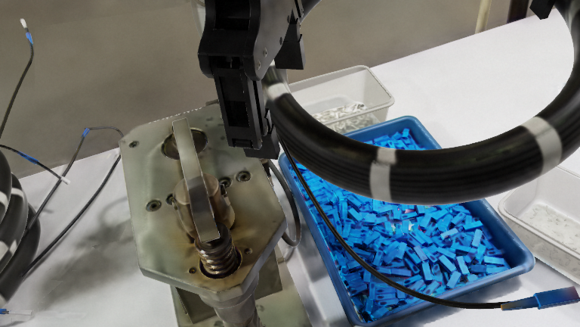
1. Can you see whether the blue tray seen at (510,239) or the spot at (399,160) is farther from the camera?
blue tray seen at (510,239)
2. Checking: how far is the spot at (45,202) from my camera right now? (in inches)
28.6
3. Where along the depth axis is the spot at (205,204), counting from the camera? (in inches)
15.5
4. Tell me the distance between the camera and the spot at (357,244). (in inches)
26.1
